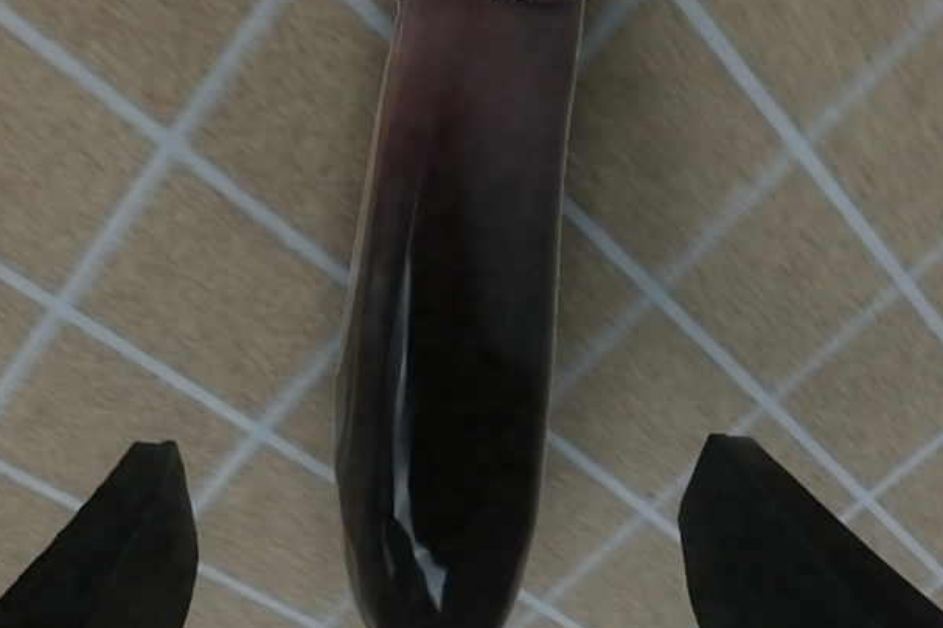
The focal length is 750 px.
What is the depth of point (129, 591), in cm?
9.0
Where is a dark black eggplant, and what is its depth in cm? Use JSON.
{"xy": [507, 11], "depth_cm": 10.6}
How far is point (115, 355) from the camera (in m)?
0.15
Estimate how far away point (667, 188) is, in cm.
15.2
